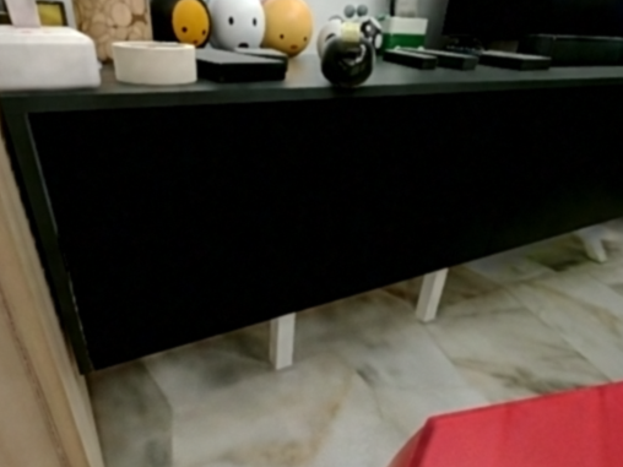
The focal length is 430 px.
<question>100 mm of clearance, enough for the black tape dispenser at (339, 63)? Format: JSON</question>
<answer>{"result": true}</answer>
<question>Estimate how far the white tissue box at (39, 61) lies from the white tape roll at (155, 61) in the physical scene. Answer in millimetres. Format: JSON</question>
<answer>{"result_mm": 116}</answer>
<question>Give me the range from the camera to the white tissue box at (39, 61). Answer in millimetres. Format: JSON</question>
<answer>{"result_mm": 405}</answer>
